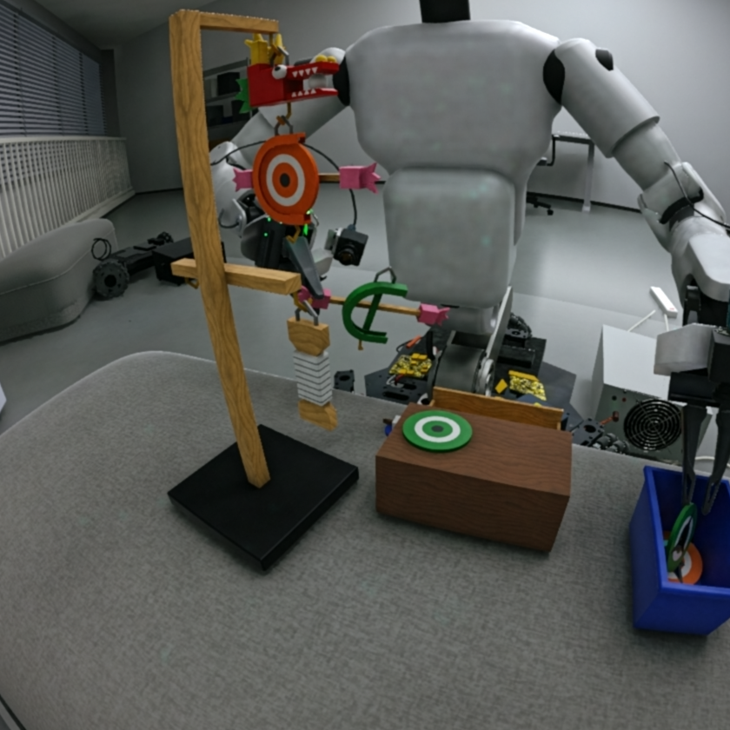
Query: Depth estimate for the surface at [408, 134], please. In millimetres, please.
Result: Somewhere near 510 mm.
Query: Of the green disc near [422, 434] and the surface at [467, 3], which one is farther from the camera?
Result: The farther one is the surface at [467, 3].
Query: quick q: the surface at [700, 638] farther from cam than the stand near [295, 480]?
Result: no
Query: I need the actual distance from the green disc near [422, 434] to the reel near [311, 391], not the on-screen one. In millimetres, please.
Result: Just about 99 mm.
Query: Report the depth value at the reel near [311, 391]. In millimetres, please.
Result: 306 mm or so.
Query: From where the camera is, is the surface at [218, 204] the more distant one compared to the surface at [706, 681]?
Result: yes
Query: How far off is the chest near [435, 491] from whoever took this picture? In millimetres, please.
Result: 323 mm or so.
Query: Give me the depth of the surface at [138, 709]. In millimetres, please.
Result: The depth is 219 mm.
